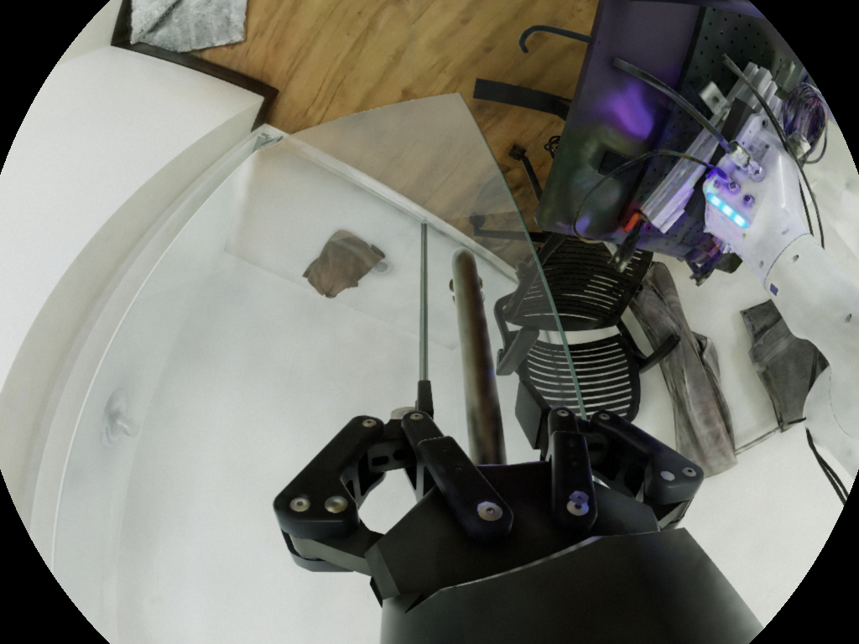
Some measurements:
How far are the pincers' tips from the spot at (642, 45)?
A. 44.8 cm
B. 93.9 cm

A

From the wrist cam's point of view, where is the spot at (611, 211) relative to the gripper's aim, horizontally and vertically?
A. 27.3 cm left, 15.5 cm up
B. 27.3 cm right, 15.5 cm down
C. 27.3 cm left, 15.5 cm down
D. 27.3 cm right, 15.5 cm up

D

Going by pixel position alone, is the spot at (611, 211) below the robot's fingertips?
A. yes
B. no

B

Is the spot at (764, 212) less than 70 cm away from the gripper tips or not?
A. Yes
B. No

A

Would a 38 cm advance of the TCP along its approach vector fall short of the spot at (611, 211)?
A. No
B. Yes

A

